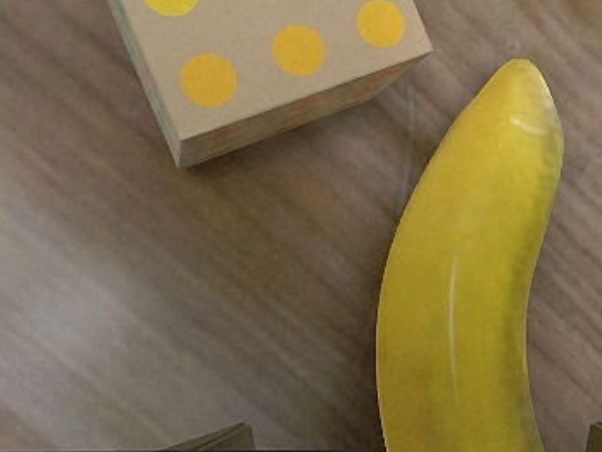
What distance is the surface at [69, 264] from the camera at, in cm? Around 19.1cm.
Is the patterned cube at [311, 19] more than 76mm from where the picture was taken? yes
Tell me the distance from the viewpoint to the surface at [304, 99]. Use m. The surface at [304, 99] sits about 0.145m away.
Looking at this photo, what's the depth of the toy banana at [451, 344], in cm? That's 17.0cm.
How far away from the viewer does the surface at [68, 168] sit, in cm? Its depth is about 19.2cm.
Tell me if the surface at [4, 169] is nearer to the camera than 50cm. yes
